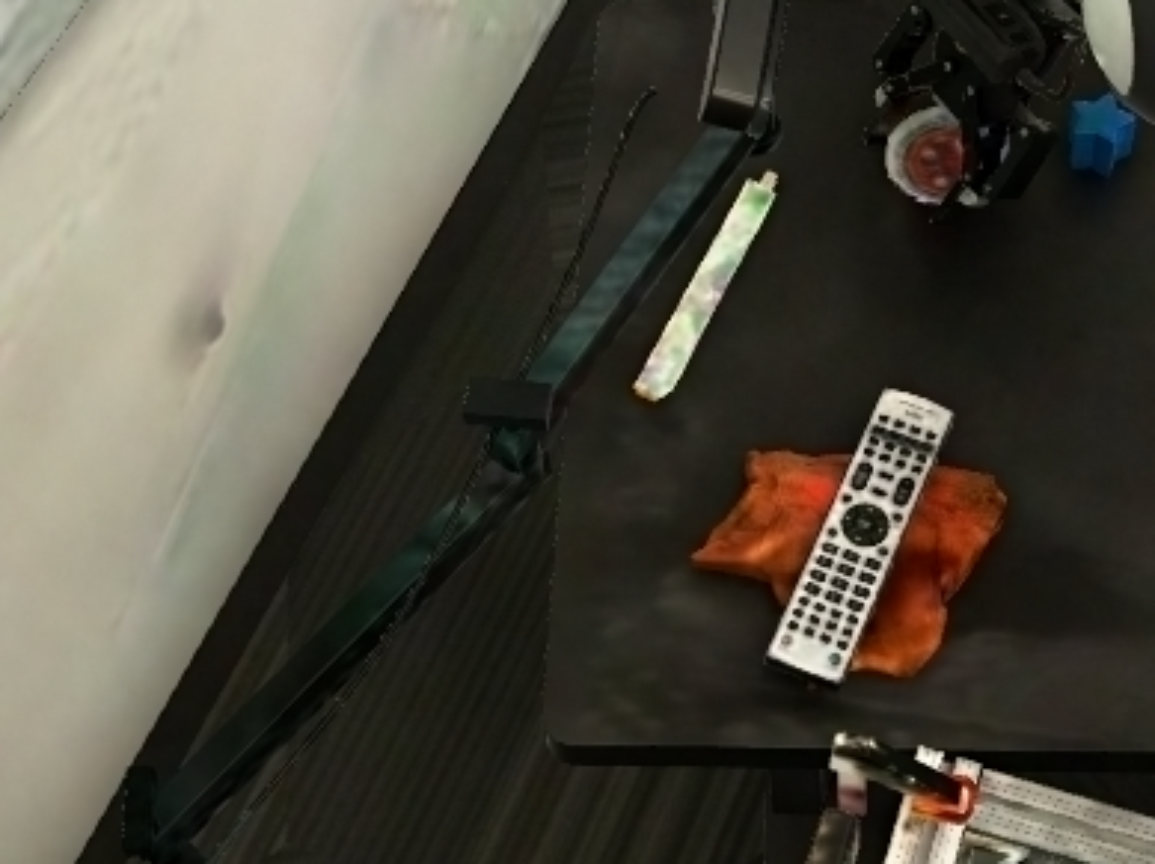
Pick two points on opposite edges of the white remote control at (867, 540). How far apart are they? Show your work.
Physical size ≈ 5.0 cm
Opposite edges: (823, 521), (899, 554)
Size in the image = √((899 - 823)² + (554 - 521)²) = 83 px
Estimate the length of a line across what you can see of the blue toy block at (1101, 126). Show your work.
Physical size ≈ 5.1 cm
Opposite edges: (1101, 97), (1101, 172)
Size in the image = 172 - 97 = 75 px
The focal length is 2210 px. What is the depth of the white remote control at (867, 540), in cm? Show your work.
Distance = focal length · physical size / size in the image = 2210 · 5.0 / 83 = 133.1 cm
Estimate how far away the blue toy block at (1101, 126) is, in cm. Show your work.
Distance = focal length · physical size / size in the image = 2210 · 5.1 / 75 = 150.3 cm
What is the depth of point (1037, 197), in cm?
152.7
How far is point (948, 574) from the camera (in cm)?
133.2
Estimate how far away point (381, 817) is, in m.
2.20
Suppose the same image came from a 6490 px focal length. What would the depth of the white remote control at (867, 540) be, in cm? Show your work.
Distance = focal length · physical size / size in the image = 6490 · 5.0 / 83 = 391.0 cm
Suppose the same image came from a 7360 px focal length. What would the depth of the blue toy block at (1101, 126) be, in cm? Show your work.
Distance = focal length · physical size / size in the image = 7360 · 5.1 / 75 = 500.5 cm
